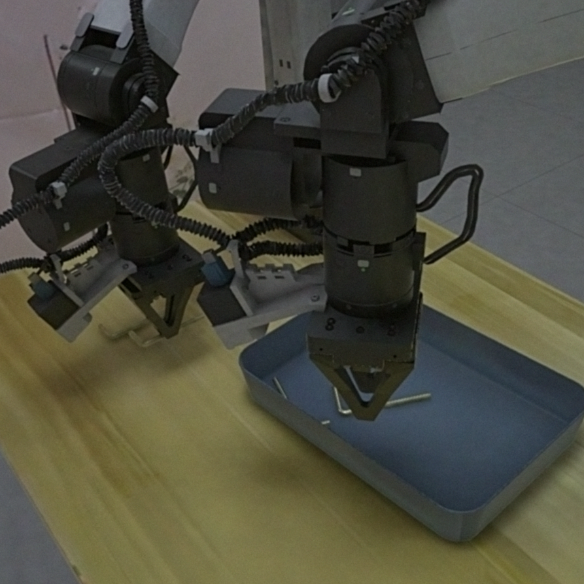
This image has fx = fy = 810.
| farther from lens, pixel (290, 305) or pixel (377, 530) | pixel (377, 530) |
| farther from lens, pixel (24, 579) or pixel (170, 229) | pixel (24, 579) |
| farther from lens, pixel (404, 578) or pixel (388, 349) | pixel (404, 578) |
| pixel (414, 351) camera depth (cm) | 50 |
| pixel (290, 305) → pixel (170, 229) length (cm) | 23 |
